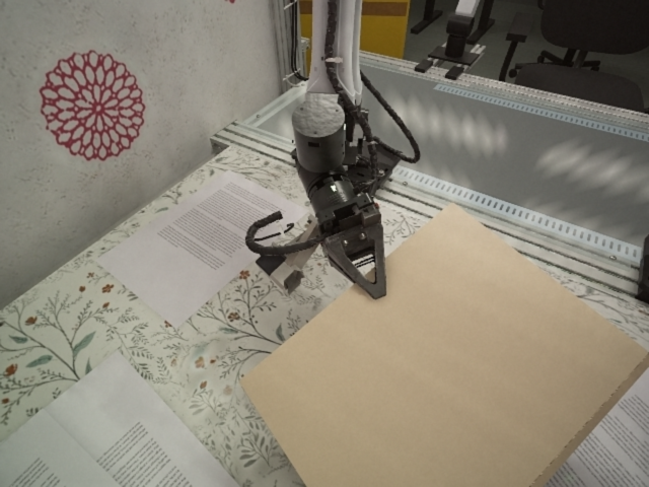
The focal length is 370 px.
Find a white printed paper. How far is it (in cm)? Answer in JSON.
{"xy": [194, 271], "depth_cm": 58.7}
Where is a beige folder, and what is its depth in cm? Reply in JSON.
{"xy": [497, 401], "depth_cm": 33.8}
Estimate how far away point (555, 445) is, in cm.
31.6
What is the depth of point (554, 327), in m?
0.360
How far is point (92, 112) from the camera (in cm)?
60.8
